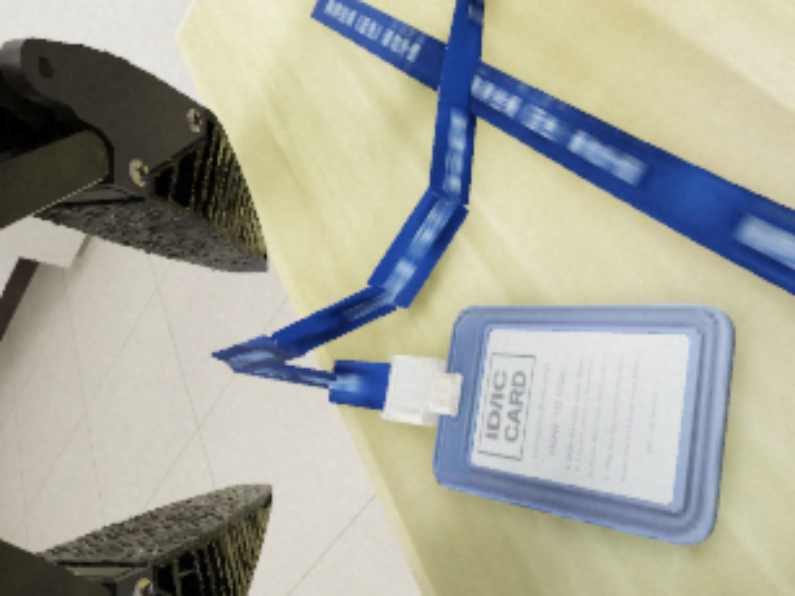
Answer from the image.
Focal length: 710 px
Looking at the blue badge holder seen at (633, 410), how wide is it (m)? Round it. 0.07 m
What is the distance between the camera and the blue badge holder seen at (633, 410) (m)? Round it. 0.22 m
